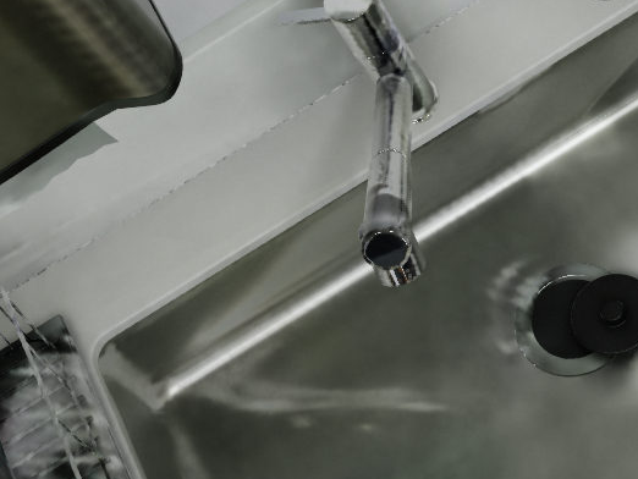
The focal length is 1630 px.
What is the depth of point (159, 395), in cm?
155.8
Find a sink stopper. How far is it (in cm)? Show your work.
Pixel: (631, 315)
Edges: (614, 273), (614, 355)
Apparent size = 355 − 273 = 82 px
True size ≈ 7.8 cm
Distance = focal length × true size ÷ apparent size = 1630 × 7.8 ÷ 82 = 155.0 cm
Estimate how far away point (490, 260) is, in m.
1.544
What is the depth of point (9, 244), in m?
1.454
